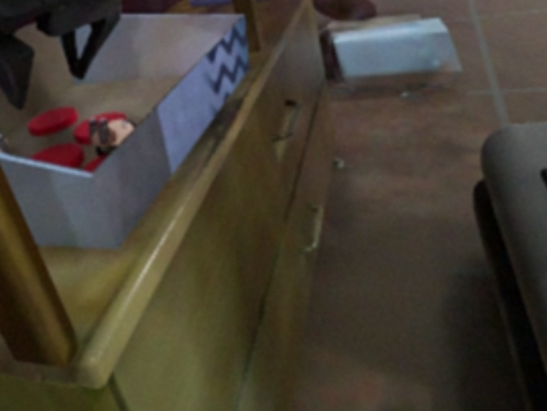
Question: What's the distance from my viewpoint to pixel x=413, y=326? Reply in plain English.
Answer: About 68.1 cm.

Question: Which one is farther, camera-wise: the white box at x=358, y=60 or pixel x=273, y=110? Reply in plain English.
Answer: The white box at x=358, y=60, it's more distant.

Question: Distance of pixel x=102, y=29 from the lens? Reply in plain English.
Answer: It's about 35.7 cm away.

Question: pixel x=436, y=123 vs pixel x=503, y=131, which is further away
Reply in plain English.
Answer: It would be pixel x=436, y=123.

Question: Compared with pixel x=177, y=35, is pixel x=375, y=237 farther from the camera? Return a boolean.
Answer: true

Question: Distance of the white box at x=358, y=60 relative to pixel x=102, y=29? Reply in plain English.
Answer: Straight line: 100.5 cm.

